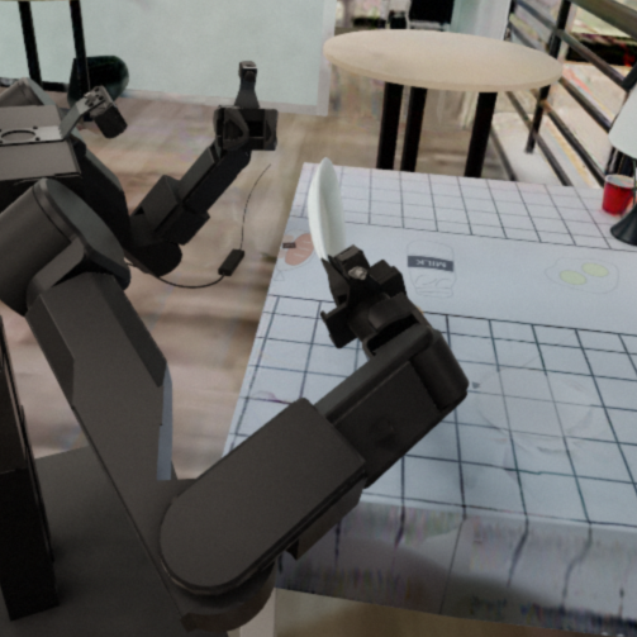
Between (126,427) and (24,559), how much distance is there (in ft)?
2.319

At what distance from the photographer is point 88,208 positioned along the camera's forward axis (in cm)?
73.7

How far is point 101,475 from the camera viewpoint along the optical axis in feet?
4.778

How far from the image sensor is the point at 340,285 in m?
0.748

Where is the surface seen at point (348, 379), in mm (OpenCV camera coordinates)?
(28, 56, 632)

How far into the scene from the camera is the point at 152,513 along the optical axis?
0.527m

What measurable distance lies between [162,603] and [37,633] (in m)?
0.211

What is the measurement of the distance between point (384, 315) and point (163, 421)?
0.836 ft

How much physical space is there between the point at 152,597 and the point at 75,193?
0.812m

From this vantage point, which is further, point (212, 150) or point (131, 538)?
point (131, 538)

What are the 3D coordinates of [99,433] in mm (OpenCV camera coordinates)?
(-182, 95, 558)

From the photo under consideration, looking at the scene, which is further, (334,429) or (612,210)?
(612,210)

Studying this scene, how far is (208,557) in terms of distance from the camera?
49.3cm

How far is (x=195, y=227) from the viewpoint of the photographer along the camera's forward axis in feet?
4.146

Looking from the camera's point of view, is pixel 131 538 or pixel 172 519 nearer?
pixel 172 519

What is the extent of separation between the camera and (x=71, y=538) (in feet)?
4.346

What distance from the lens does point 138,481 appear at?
539mm
